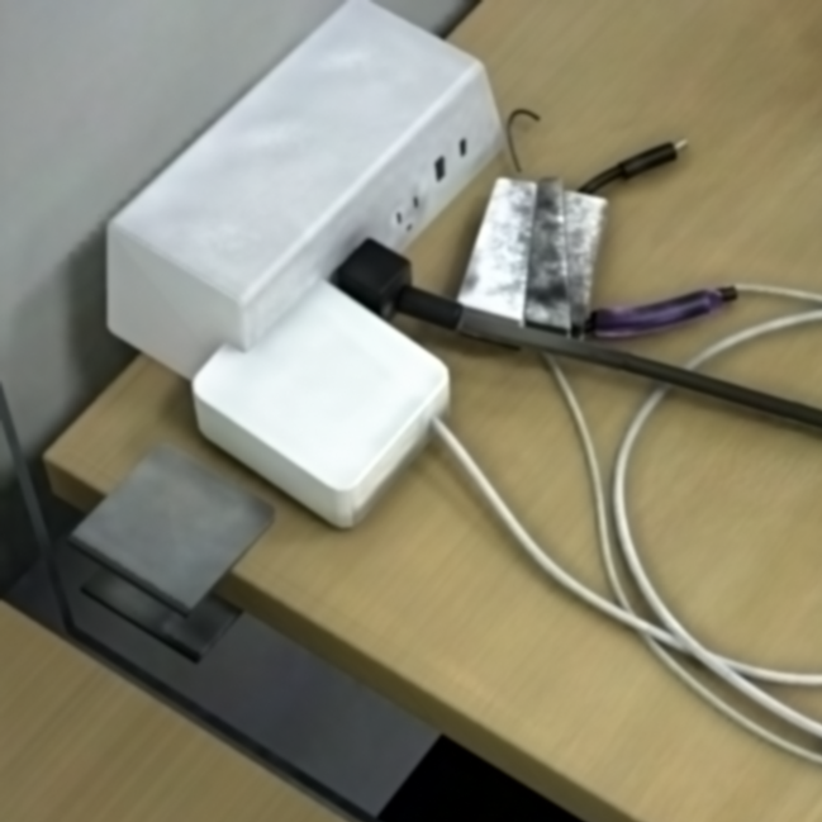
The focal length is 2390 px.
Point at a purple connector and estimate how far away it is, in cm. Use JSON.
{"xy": [713, 300], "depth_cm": 102.0}
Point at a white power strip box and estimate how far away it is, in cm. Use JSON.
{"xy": [392, 164], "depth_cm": 98.9}
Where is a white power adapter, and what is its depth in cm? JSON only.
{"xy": [357, 373], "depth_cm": 95.9}
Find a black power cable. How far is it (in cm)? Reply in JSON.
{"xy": [380, 275], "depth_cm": 97.9}
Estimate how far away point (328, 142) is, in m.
0.987
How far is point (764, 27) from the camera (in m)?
1.121
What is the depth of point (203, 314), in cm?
95.9
